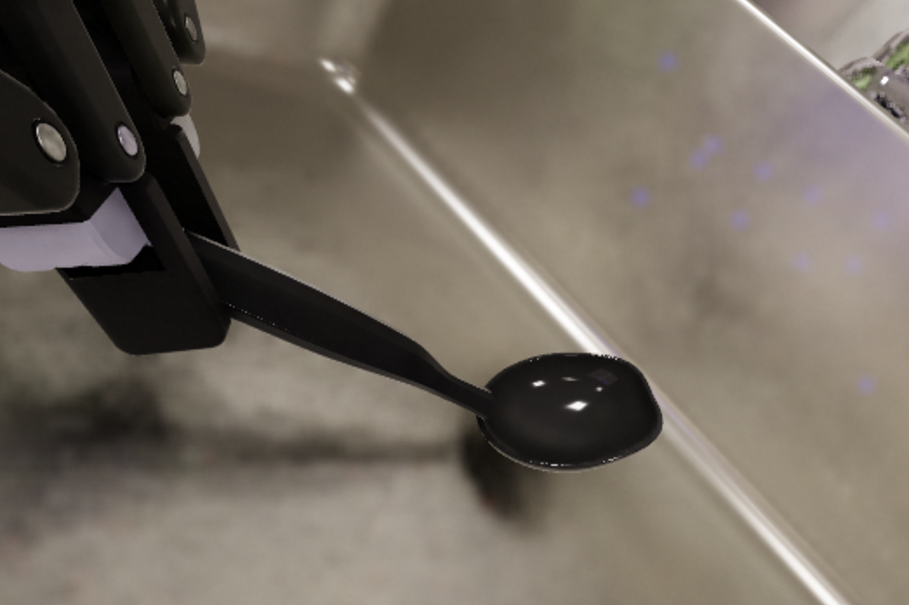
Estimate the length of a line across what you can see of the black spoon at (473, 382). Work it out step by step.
Actual span ≈ 14.0 cm
Endpoints: (224, 308), (656, 437)
Span in the image = √((656 − 224)² + (437 − 308)²) = 451 px
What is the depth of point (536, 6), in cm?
23.9
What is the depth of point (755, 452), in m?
0.240
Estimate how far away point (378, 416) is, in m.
0.157
